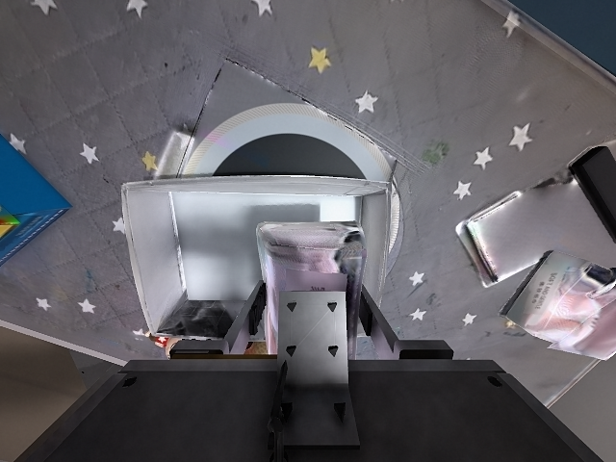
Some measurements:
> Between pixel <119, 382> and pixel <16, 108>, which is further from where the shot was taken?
pixel <16, 108>
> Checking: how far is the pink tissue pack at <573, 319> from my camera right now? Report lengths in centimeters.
27.6 centimeters
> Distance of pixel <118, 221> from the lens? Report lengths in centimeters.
28.0 centimeters
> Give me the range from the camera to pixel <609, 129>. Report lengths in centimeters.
25.6 centimeters
